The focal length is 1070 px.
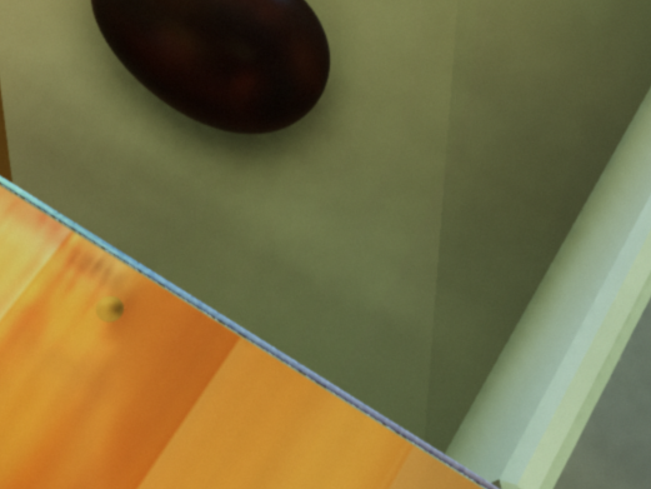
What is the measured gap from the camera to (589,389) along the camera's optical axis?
6.59 inches

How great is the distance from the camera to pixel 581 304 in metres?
0.185

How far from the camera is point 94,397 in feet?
0.527

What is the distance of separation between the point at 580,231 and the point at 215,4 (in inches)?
3.90

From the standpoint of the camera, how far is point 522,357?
0.220 m

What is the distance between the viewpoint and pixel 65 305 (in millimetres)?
164

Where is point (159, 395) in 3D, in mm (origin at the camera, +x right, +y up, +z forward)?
(-24, -22, 161)

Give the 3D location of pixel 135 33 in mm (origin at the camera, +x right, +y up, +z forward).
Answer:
(-43, 48, 246)

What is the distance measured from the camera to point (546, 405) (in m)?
0.167

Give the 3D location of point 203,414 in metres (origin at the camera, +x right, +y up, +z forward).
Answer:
(-0.018, -0.025, 0.161)

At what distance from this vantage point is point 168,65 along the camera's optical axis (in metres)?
0.245

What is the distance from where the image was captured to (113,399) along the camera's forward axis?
6.33 inches

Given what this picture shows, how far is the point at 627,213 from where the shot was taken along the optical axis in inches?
7.66
